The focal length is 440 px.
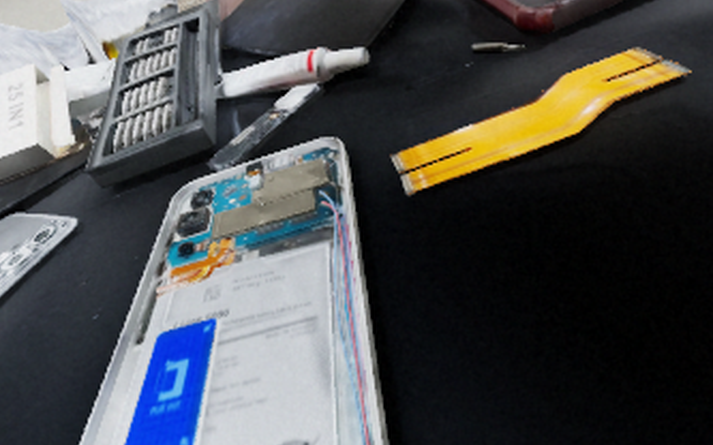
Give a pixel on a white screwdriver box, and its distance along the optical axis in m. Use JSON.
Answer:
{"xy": [18, 116], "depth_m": 0.250}

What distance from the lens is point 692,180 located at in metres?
0.12

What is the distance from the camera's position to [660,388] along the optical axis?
0.09 m

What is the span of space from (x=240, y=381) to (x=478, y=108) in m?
0.13

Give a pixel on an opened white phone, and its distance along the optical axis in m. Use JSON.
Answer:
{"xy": [243, 373], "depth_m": 0.116}

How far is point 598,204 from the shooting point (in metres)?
0.13

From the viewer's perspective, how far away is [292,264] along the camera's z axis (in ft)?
0.45

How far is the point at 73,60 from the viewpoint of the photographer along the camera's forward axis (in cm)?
38.0

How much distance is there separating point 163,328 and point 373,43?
17.0 cm

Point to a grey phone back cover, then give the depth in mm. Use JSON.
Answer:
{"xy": [1, 270], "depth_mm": 191}

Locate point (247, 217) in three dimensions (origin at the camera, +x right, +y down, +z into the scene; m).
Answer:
(-0.041, -0.004, 0.160)

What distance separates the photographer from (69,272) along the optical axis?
7.23 inches

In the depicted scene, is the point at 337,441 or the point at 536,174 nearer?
the point at 337,441

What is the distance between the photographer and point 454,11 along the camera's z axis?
234mm

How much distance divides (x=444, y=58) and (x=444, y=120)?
5.0cm

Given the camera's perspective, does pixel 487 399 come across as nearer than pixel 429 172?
Yes

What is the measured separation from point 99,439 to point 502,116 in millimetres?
159

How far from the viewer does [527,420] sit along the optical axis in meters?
0.10

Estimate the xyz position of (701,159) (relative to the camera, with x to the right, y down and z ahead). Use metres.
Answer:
(0.096, -0.019, 0.127)

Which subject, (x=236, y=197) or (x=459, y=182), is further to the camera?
(x=236, y=197)
